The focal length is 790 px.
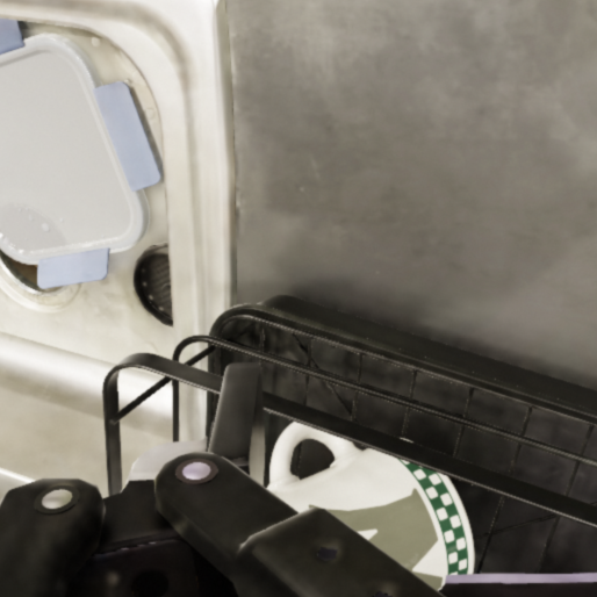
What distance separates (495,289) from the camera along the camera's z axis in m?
0.391

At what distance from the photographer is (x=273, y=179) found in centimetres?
41.3

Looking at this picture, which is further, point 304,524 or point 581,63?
point 581,63

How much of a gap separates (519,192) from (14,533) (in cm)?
31.0

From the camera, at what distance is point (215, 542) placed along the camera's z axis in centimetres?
9.6

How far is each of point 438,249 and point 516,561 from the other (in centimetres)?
19.2

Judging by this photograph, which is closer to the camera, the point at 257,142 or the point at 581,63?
the point at 581,63

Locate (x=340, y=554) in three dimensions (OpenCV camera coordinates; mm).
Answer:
(5, 28, 86)

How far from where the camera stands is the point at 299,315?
0.404m

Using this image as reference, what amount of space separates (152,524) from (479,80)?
0.290m

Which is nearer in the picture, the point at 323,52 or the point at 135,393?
the point at 323,52

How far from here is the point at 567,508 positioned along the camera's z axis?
284mm

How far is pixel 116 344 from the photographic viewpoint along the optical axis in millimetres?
707

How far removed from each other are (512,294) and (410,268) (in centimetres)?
5.2

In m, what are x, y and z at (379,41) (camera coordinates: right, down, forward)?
(0.036, -0.116, 0.358)

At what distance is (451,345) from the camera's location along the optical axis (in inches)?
16.39

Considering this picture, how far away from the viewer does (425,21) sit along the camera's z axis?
34.6 centimetres
